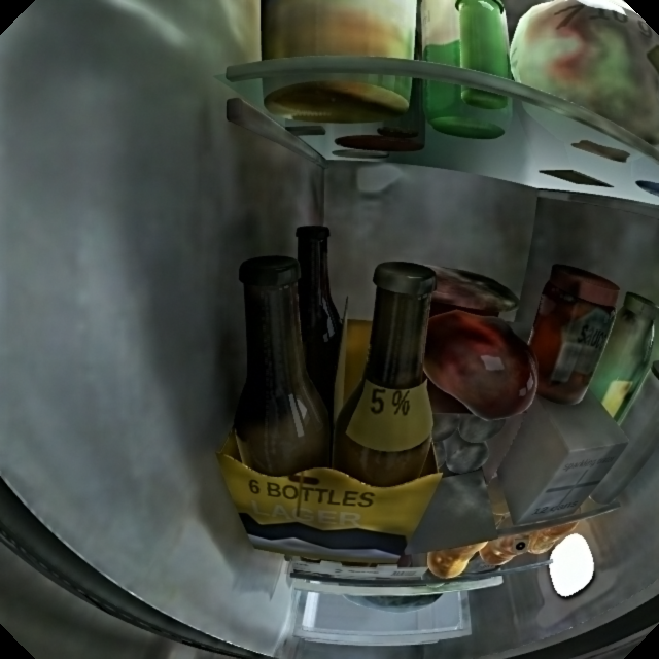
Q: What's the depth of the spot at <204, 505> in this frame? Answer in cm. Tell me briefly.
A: 13.6 cm.
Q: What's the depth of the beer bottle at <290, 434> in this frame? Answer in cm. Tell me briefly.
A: 14.9 cm.
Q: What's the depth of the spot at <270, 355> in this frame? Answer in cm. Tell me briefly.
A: 13.9 cm.
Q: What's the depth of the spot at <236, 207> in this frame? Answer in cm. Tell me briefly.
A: 15.8 cm.
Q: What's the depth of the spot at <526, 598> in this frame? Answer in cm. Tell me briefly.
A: 30.0 cm.
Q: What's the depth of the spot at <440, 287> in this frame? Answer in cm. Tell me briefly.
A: 25.1 cm.
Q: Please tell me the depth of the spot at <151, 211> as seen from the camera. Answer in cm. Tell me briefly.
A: 8.7 cm or so.
